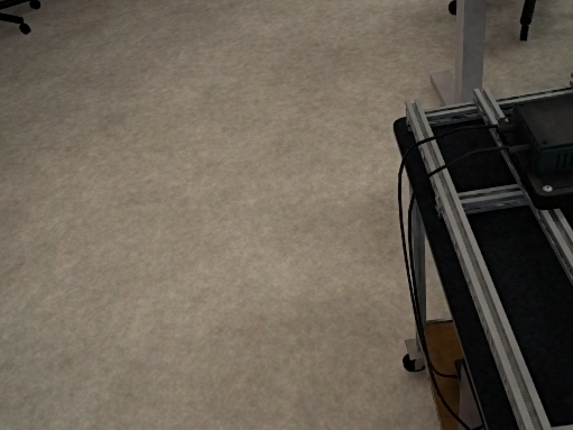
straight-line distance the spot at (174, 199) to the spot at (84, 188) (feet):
1.2
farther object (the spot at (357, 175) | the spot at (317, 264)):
spot at (357, 175)
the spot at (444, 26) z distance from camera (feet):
7.6
